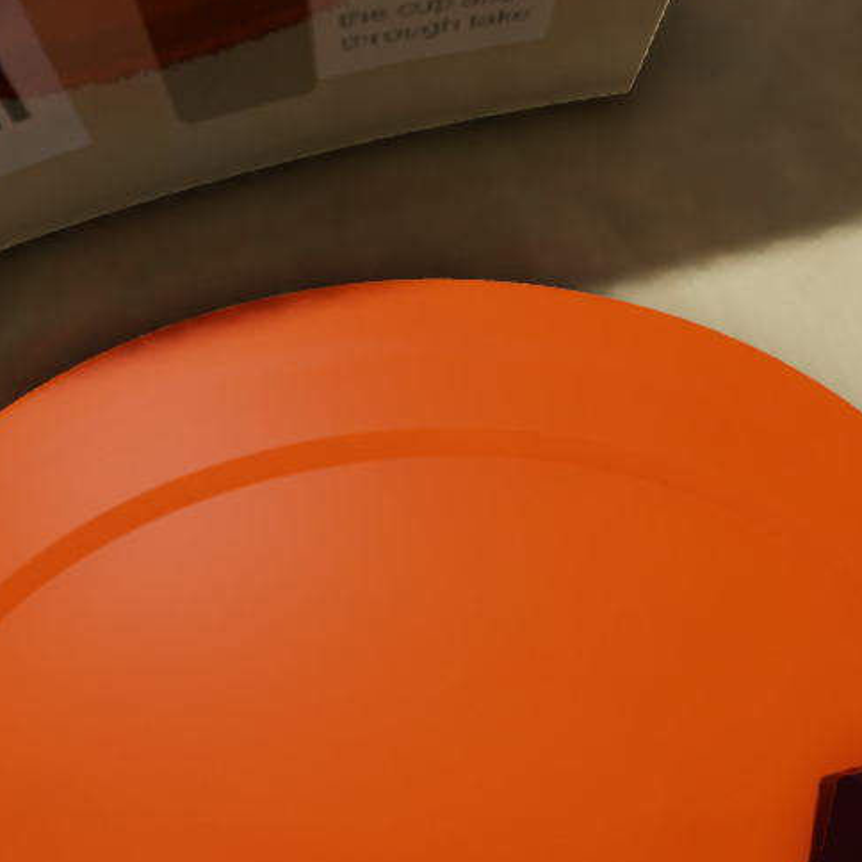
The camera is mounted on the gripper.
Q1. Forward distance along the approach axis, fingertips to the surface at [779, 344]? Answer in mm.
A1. 14 millimeters

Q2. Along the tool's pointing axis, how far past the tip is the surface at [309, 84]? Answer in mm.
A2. 8 millimeters

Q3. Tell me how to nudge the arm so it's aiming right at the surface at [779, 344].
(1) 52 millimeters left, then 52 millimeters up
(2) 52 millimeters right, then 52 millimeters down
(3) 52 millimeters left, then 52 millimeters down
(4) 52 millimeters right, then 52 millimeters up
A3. 4

